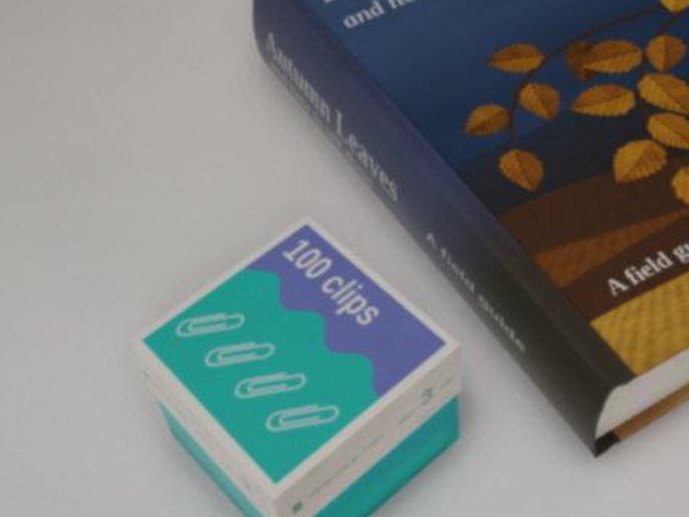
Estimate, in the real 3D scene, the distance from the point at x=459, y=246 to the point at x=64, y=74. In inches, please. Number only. 8.8
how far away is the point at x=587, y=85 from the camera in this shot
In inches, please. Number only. 16.1
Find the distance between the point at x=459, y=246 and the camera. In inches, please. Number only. 15.0
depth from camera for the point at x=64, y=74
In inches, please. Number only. 19.9
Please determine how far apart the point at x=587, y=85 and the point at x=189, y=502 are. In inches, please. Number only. 8.2
